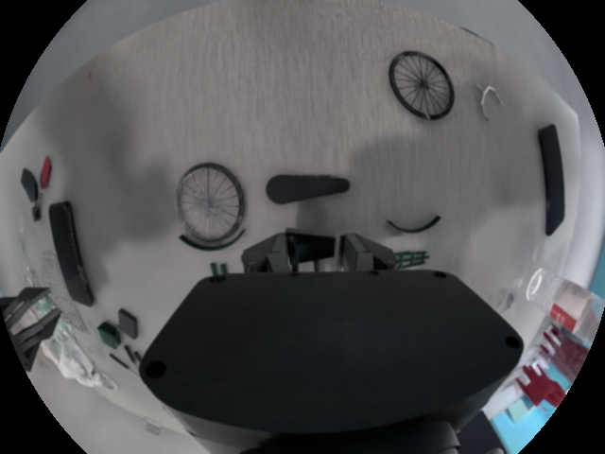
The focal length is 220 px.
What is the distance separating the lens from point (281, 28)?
12.7 centimetres

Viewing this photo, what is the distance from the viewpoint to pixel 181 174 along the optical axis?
0.527ft

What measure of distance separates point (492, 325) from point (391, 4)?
0.838ft

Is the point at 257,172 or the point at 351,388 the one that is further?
the point at 257,172

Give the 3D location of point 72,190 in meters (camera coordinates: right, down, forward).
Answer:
(-0.296, -0.047, 0.160)

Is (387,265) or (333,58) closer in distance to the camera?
(387,265)

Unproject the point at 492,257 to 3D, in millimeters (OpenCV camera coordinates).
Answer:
(226, 36, 184)

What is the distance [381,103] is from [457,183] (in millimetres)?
101

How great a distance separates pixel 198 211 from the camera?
0.17m

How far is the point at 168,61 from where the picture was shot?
0.429 feet

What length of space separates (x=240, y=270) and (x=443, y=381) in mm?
179

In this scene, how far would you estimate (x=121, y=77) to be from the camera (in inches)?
5.10

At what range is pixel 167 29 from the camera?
0.390ft

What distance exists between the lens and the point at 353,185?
16.4cm

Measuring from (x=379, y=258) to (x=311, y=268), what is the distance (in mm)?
85

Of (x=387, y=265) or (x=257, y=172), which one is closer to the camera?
(x=387, y=265)

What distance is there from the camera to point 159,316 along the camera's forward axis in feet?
0.66
